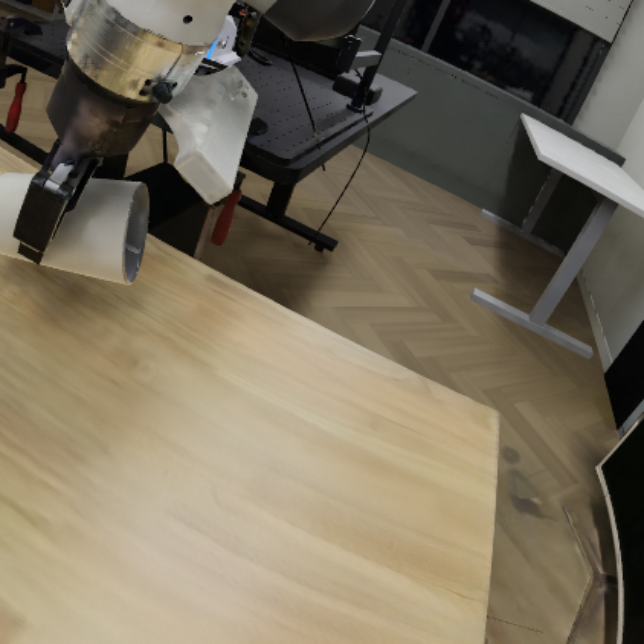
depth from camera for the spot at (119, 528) 30.5 cm
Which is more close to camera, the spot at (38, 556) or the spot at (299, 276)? the spot at (38, 556)
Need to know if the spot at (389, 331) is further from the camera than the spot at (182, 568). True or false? true
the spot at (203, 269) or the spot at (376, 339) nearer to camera the spot at (203, 269)
